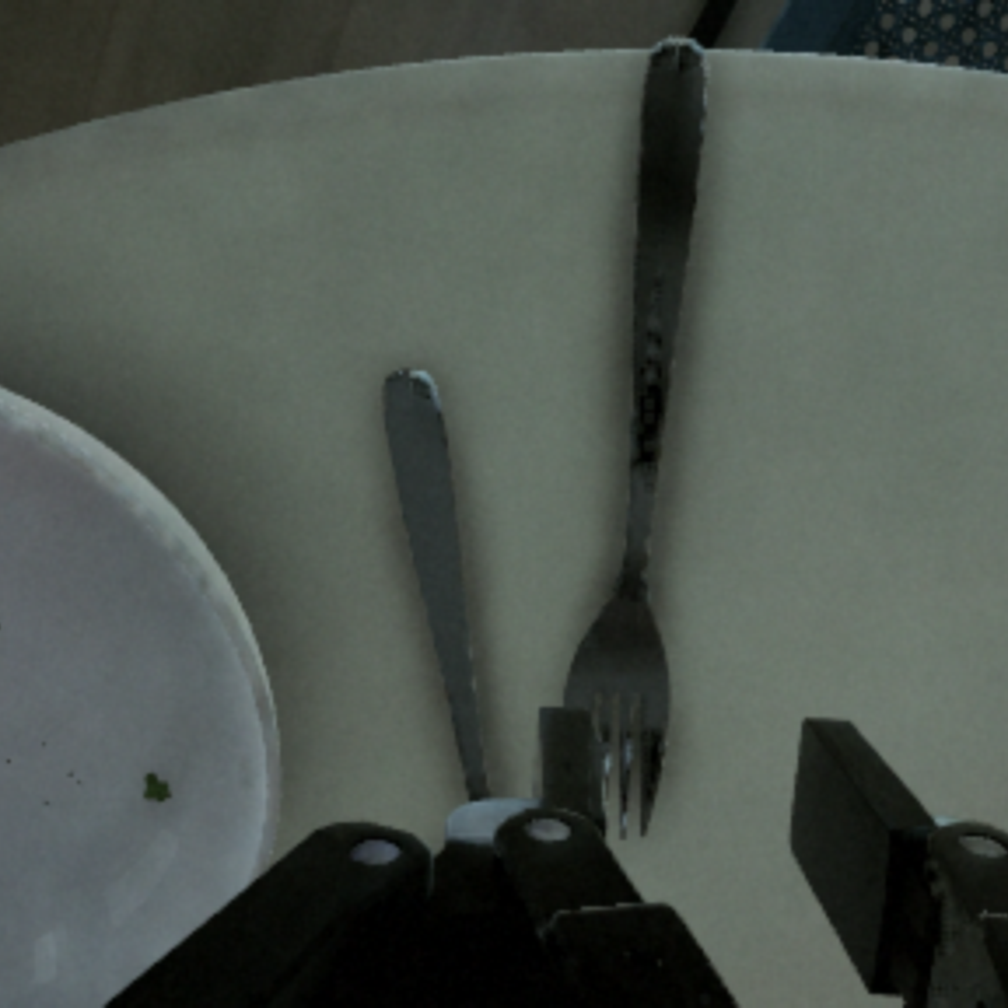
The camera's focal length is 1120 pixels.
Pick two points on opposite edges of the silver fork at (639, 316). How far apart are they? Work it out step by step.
Actual span: about 15.5 cm
Endpoints: (617, 692), (656, 46)
Span in the image = sqrt((656 - 617)^2 + (692 - 46)^2) = 647 px
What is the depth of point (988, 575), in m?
0.28
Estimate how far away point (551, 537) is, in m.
0.28
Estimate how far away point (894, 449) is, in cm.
27.1
